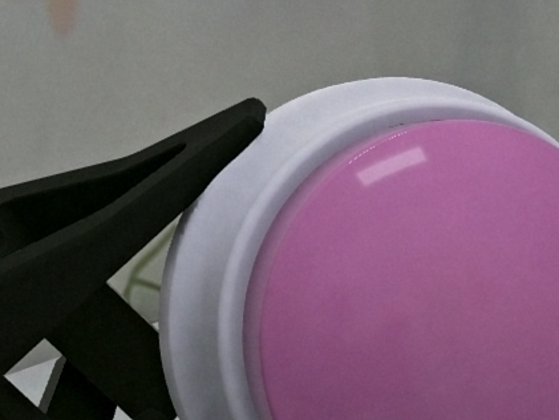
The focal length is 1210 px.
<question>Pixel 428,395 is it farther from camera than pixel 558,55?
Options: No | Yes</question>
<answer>No</answer>
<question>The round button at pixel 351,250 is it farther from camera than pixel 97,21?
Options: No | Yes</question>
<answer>No</answer>
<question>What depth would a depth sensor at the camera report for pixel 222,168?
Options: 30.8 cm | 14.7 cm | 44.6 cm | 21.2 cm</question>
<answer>21.2 cm</answer>
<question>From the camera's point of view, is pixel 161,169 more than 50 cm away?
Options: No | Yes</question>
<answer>No</answer>
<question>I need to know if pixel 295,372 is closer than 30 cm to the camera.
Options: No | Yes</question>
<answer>Yes</answer>
